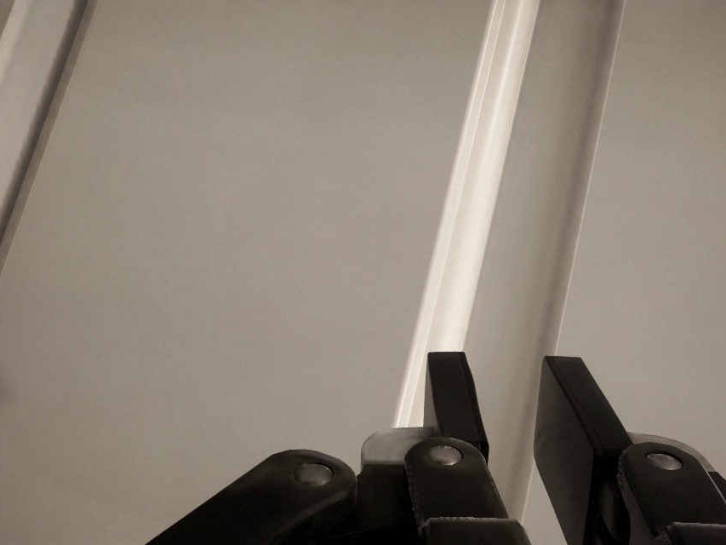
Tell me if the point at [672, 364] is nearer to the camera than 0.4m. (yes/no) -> Yes
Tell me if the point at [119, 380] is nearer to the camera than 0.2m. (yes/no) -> No
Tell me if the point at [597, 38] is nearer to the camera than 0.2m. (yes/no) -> No
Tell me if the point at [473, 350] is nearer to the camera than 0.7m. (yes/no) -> Yes
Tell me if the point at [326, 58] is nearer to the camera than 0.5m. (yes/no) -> Yes
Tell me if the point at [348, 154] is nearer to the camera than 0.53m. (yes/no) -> Yes
